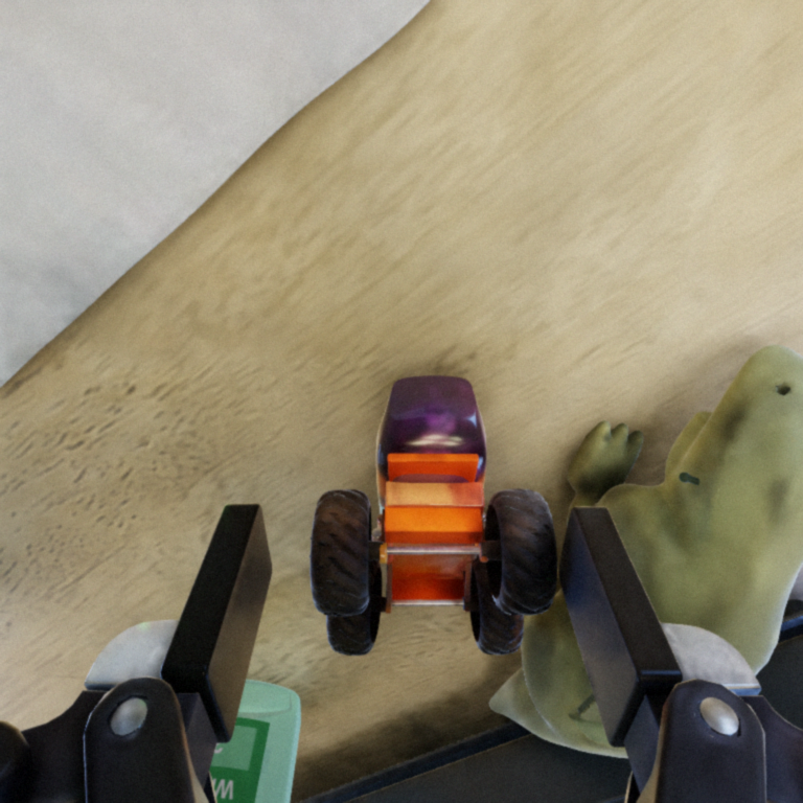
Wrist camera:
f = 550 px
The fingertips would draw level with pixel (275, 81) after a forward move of 4 centimeters.
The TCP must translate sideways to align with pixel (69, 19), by 6 centimeters left.
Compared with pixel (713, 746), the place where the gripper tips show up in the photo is higher.
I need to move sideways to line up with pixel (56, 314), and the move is 9 centimeters left.
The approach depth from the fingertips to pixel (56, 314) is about 3 centimeters.
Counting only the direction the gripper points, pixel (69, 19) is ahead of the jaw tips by 3 centimeters.
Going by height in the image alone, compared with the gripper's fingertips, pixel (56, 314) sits higher.
